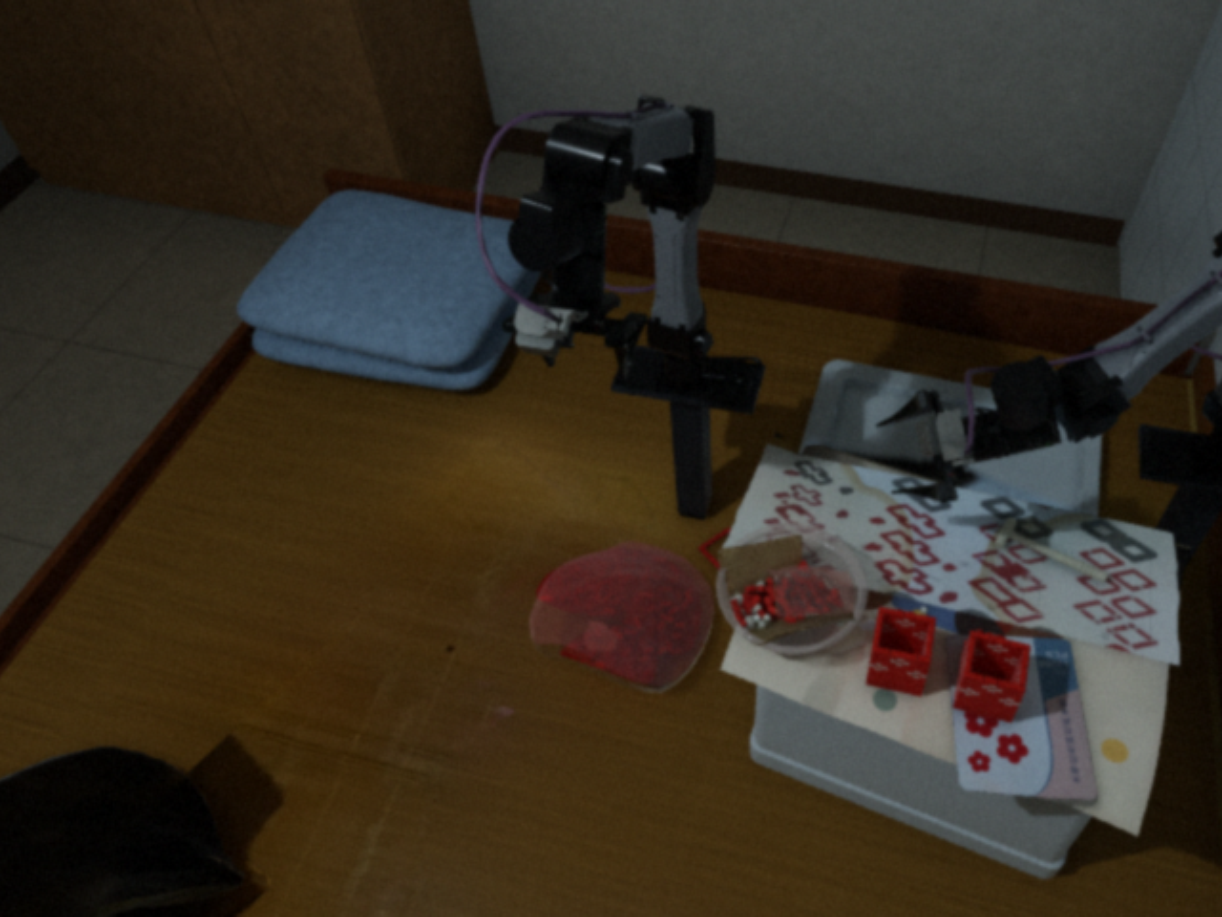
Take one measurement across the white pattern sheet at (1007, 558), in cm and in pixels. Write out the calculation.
Actual size ≈ 59.9 cm
Opposite edges: (744, 494), (1179, 600)
Size in pixels = √((1179 − 744)² + (600 − 494)²) = 448 px
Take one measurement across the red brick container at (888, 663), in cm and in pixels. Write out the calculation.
Actual size ≈ 6.9 cm
Opposite edges: (872, 646), (931, 656)
Size in pixels = √((931 − 872)² + (656 − 646)²) = 60 px
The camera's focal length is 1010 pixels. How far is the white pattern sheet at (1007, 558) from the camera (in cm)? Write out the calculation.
Distance = focal length × actual size / size in pixels = 1010 × 59.9 / 448 = 135.0 cm
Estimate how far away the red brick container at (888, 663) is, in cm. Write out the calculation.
Distance = focal length × actual size / size in pixels = 1010 × 6.9 / 60 = 116.2 cm
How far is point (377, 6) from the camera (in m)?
2.53
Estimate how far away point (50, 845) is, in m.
1.38
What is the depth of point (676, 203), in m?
1.31
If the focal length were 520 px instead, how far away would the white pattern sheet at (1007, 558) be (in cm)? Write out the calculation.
Distance = focal length × actual size / size in pixels = 520 × 59.9 / 448 = 69.5 cm
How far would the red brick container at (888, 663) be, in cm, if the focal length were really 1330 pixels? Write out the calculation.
Distance = focal length × actual size / size in pixels = 1330 × 6.9 / 60 = 152.9 cm
